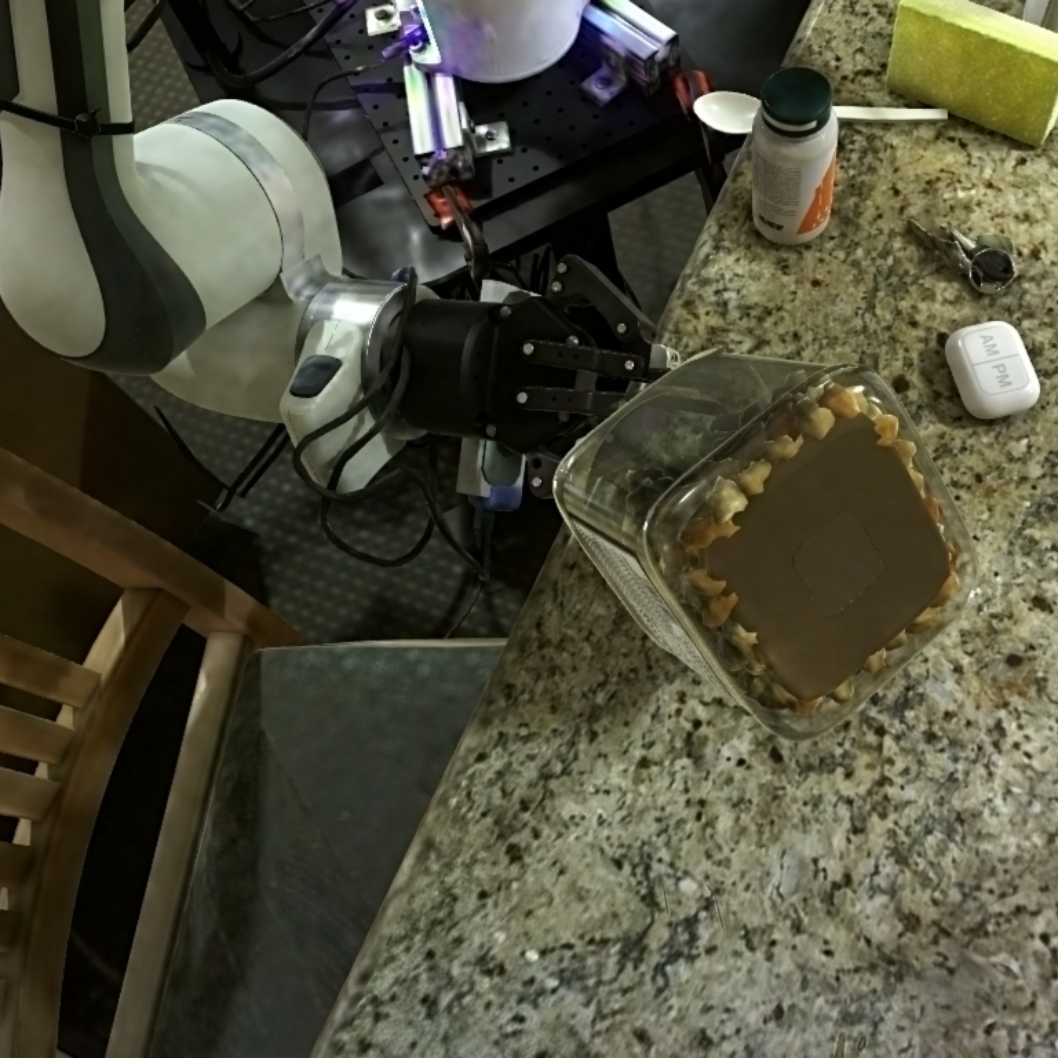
- more remote of the white spoon at (723, 113) and the small white case: The white spoon.
- 3D distance between the yellow sponge at (996, 53) and the clear jar at (796, 613): 442mm.
- which farther the yellow sponge vs the clear jar at (796, 613): The yellow sponge.
